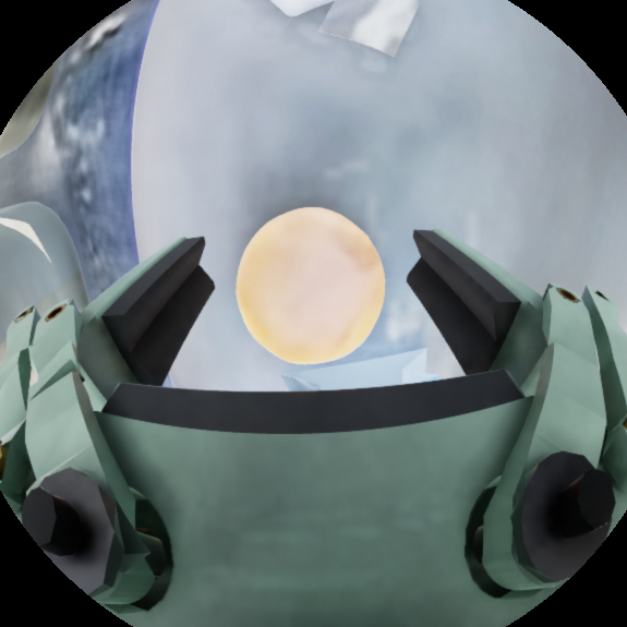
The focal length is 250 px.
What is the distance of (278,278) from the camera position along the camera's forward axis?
0.129 metres

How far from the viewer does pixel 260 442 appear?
2.0 centimetres

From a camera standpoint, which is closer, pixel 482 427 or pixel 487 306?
pixel 482 427

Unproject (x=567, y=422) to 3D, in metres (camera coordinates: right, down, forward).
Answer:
(0.023, 0.010, 0.013)

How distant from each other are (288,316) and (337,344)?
36 mm

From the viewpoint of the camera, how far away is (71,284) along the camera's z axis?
4.65 inches

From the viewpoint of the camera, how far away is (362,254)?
12.4 centimetres

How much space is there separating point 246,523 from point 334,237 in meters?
0.119

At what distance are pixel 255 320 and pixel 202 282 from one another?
0.201ft

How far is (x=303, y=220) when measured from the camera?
0.115 m

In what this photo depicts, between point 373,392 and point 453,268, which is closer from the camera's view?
point 373,392

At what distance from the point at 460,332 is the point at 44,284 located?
0.210 metres

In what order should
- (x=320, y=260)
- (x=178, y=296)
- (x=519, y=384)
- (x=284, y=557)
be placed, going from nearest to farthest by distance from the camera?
(x=284, y=557) → (x=519, y=384) → (x=178, y=296) → (x=320, y=260)

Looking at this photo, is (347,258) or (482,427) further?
(347,258)

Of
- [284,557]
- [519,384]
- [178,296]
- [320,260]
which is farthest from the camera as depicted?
[320,260]

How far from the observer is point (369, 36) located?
0.067 m

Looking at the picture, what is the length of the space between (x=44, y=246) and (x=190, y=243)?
0.133 metres

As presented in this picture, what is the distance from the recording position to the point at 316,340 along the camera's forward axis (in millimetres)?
153

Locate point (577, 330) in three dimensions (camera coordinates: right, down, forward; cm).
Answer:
(4.2, 0.3, 2.4)

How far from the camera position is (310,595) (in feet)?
0.030

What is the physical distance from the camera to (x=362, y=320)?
147mm

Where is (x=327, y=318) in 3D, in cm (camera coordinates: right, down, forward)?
(0.8, 0.3, 14.4)

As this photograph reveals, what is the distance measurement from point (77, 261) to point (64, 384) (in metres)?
0.185
